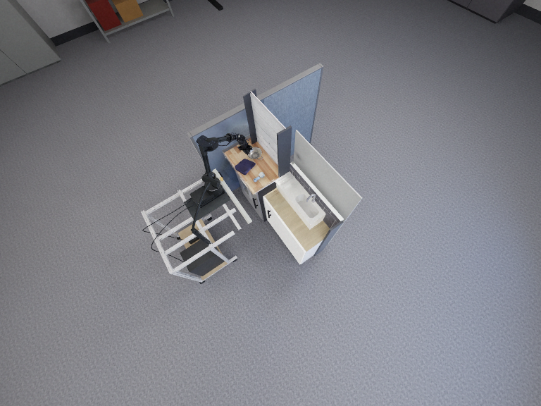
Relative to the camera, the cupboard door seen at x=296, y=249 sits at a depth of 1.57 m.
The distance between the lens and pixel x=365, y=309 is 1.68 m.
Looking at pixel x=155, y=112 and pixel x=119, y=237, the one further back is pixel x=155, y=112.
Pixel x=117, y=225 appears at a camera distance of 2.06 m.
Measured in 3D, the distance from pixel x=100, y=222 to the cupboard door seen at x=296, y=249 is 1.82 m.
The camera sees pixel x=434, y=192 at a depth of 2.03 m.
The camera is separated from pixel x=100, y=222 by 2.08 m.
